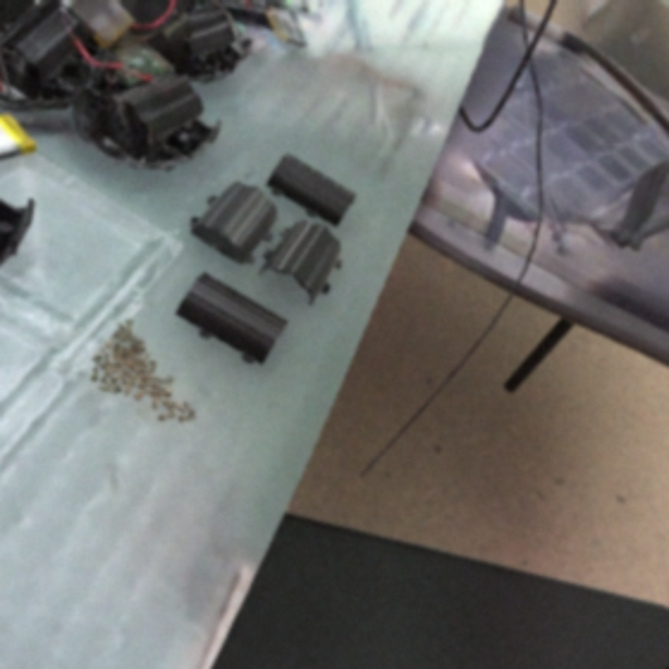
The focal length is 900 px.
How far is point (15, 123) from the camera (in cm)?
35.5
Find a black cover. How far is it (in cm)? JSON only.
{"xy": [287, 175], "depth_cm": 40.3}
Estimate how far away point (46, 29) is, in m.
0.368
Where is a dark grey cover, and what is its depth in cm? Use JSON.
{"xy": [232, 237], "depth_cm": 36.1}
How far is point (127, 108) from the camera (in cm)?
36.4
